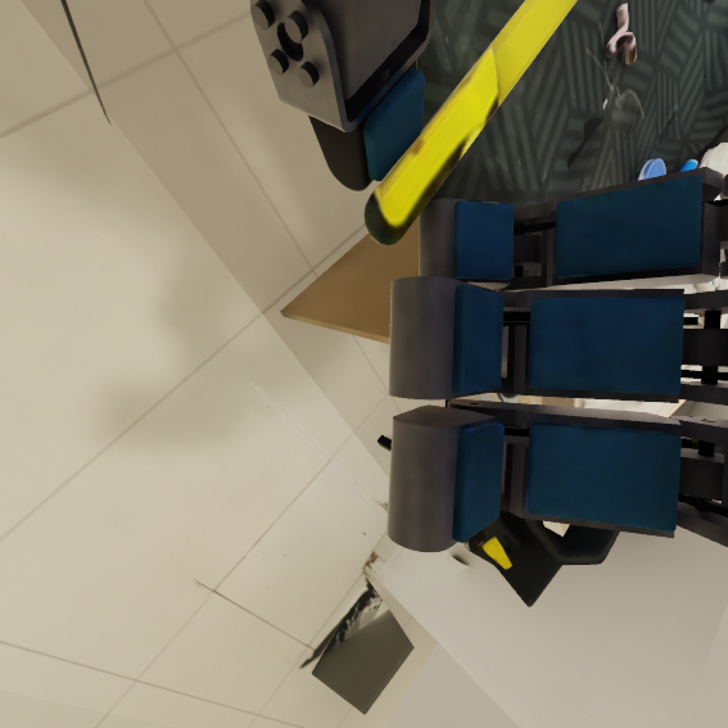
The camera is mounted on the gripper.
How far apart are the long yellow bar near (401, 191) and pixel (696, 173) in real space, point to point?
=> about 7.3 centimetres
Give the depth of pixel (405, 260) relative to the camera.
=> about 79.4 centimetres
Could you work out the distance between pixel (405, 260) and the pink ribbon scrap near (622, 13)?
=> about 59.6 centimetres
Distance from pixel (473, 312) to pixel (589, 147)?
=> about 22.3 centimetres
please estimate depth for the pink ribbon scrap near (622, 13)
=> about 20.1 centimetres
